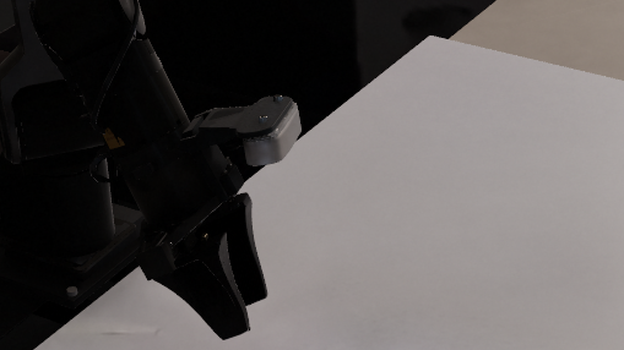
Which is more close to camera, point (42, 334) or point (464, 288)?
point (464, 288)
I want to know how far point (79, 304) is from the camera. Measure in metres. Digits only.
1.30
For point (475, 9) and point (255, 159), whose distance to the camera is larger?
point (475, 9)
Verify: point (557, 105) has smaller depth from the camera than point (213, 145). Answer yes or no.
no
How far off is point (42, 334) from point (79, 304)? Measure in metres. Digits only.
1.27
